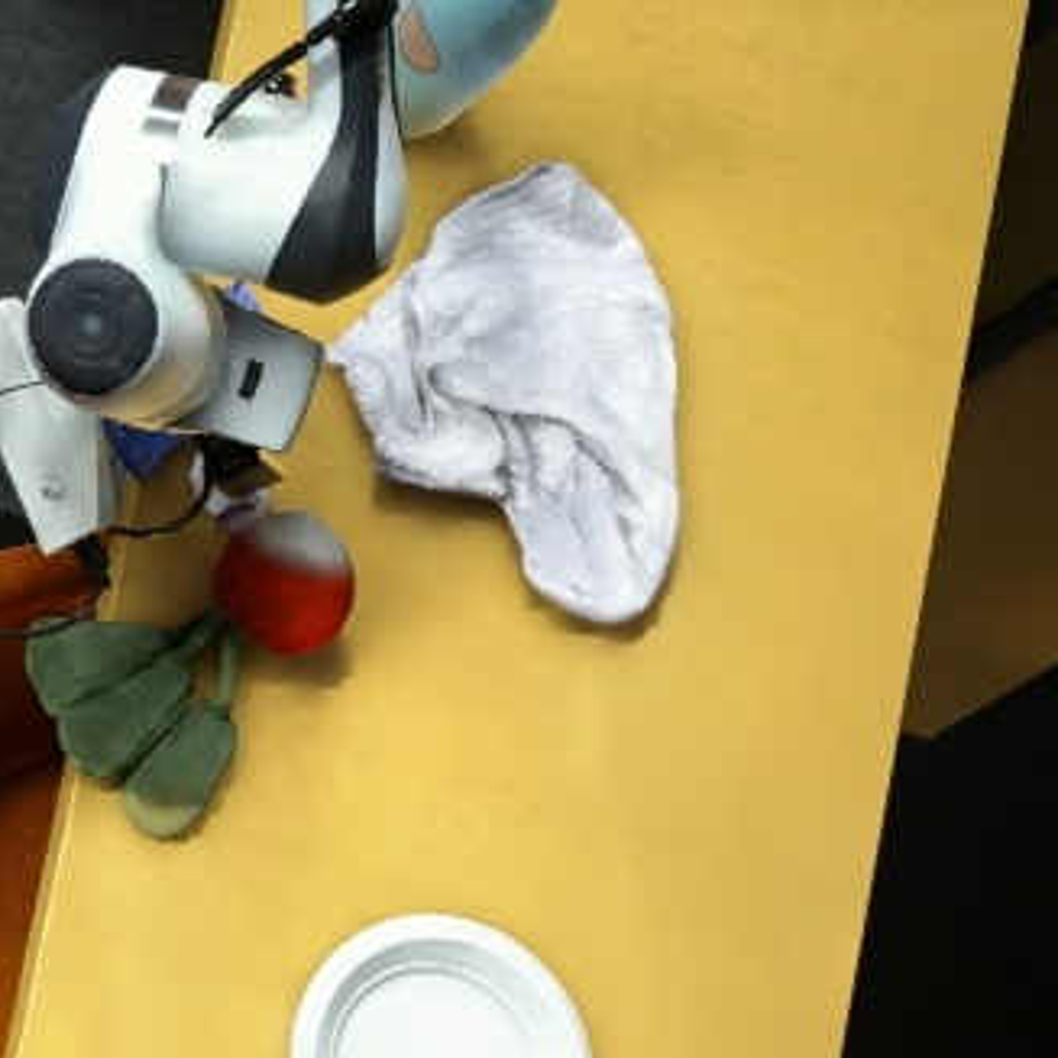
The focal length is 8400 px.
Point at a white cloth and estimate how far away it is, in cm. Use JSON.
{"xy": [496, 338], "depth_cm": 461.7}
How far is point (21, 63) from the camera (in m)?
5.412
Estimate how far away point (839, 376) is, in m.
4.697
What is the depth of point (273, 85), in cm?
429.0
